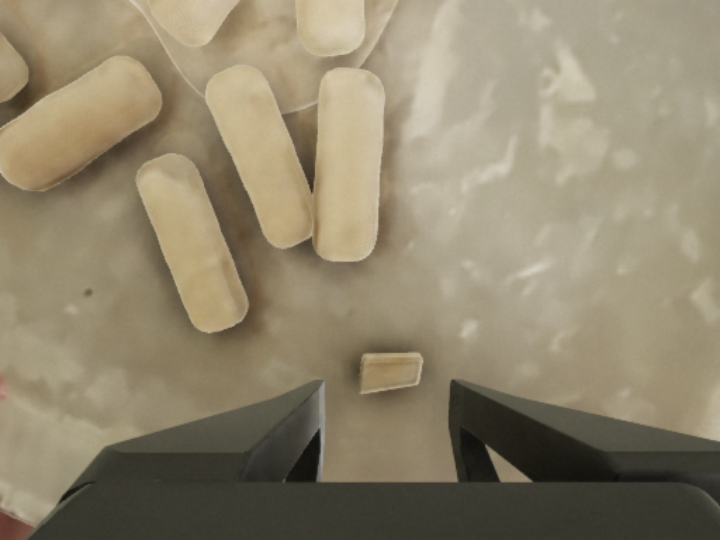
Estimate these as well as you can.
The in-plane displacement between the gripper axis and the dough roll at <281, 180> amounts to three centimetres left and six centimetres up.
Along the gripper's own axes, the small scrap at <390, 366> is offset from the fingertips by zero centimetres right, zero centimetres up and two centimetres forward.
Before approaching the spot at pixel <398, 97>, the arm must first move one centimetre right and eight centimetres up.
